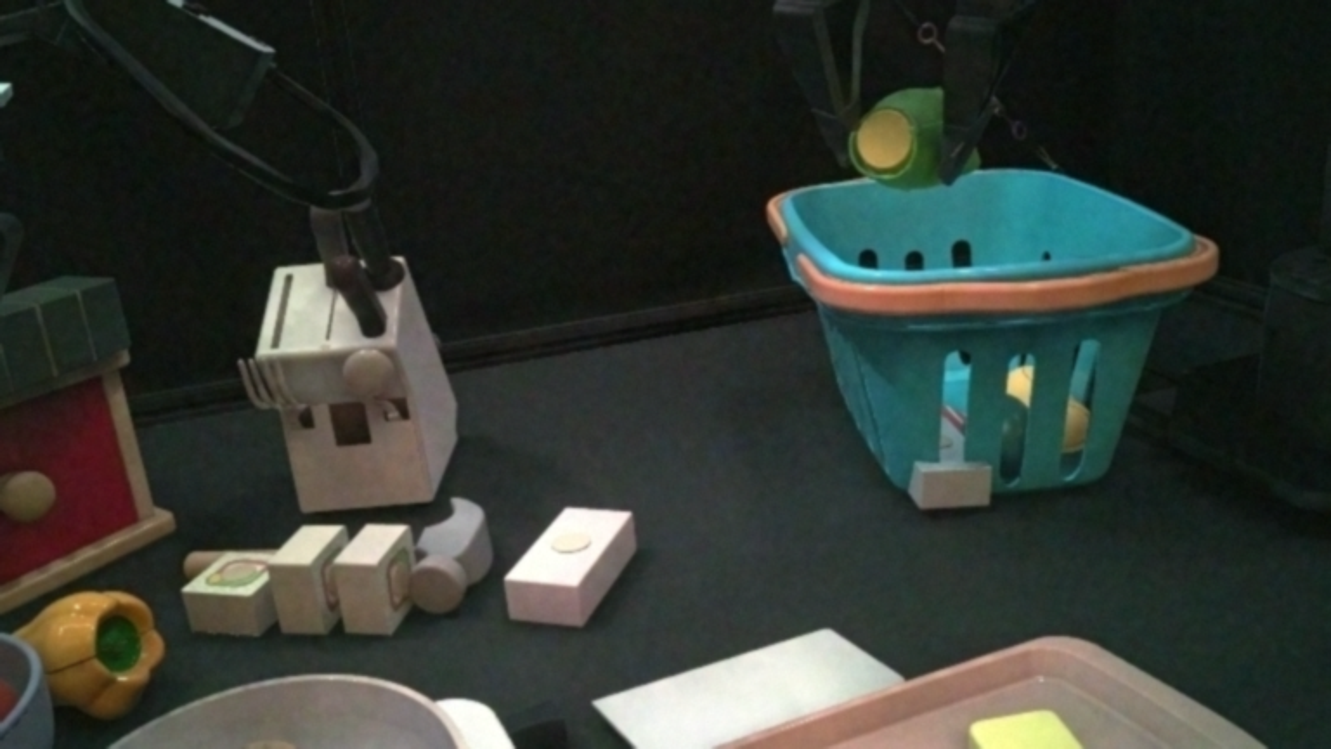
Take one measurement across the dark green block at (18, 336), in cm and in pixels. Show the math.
True size ≈ 3.9 cm
Endpoints: (10, 303), (32, 385)
Apparent size = √((32 - 10)² + (385 - 303)²) = 85 px
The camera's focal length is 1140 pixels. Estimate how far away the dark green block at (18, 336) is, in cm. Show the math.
Depth = focal length × true size / apparent size = 1140 × 3.9 / 85 = 52.3 cm
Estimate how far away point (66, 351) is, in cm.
54.8
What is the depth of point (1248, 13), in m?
0.794
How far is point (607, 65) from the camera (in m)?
0.841
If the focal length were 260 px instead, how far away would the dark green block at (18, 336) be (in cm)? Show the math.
Depth = focal length × true size / apparent size = 260 × 3.9 / 85 = 11.9 cm
